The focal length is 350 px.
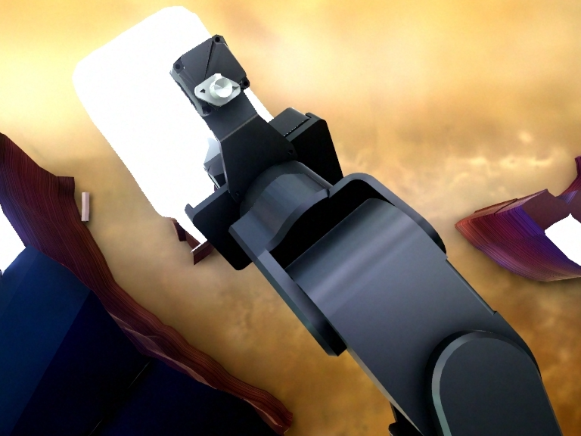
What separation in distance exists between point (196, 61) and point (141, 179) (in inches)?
8.89

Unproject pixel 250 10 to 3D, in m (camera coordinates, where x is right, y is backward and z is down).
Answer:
(-0.056, -0.486, -0.292)

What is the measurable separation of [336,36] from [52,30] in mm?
383

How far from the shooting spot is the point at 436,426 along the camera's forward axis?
132 millimetres

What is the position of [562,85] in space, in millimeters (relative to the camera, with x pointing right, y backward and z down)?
(402, -510, -196)

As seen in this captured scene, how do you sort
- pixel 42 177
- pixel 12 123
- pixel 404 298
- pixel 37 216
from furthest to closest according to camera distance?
pixel 12 123 > pixel 42 177 > pixel 37 216 > pixel 404 298

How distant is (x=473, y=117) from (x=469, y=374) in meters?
0.458

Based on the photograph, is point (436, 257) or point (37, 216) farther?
point (37, 216)

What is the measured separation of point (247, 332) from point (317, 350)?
9.1 cm

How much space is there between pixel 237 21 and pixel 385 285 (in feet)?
1.530

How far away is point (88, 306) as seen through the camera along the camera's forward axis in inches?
12.72

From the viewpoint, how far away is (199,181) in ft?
1.133

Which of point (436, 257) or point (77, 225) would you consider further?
point (77, 225)

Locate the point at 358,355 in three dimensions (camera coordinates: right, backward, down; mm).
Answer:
(28, -140, 56)

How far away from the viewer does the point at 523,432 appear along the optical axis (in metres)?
0.126

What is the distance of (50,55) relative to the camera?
1.492 feet

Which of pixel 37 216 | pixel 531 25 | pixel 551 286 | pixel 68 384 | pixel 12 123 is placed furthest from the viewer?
pixel 531 25

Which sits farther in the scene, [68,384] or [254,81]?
[254,81]

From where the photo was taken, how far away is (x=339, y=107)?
0.478 meters

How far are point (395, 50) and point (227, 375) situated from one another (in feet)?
1.617

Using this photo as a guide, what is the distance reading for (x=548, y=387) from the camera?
0.450m

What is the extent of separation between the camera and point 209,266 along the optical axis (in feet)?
1.430

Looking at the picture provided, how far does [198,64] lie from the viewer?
0.146 m
